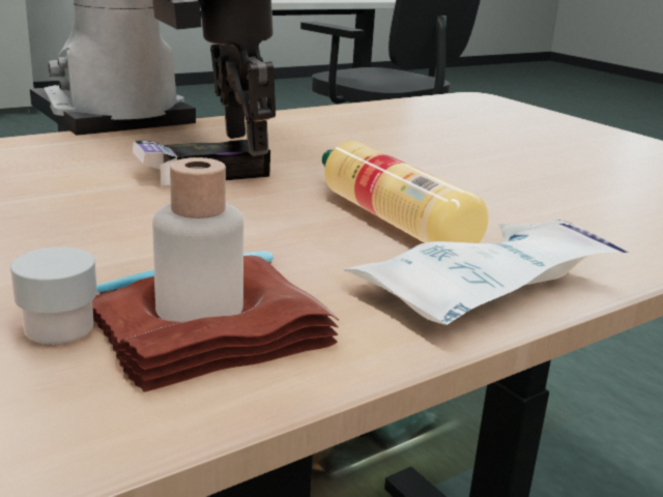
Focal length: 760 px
<question>Guess how far the small jar @ (36, 331) is from the lens.
Options: 50 cm | 25 cm | 7 cm | 13 cm</question>
<answer>50 cm</answer>
<question>What's the camera depth reading for the white packet @ (431, 284)?
Options: 30 cm | 107 cm | 56 cm</question>
<answer>56 cm</answer>
<question>Tell me the distance between the camera and the yellow bottle @ (436, 221).
Options: 462 cm | 66 cm | 241 cm | 126 cm</question>
<answer>66 cm</answer>
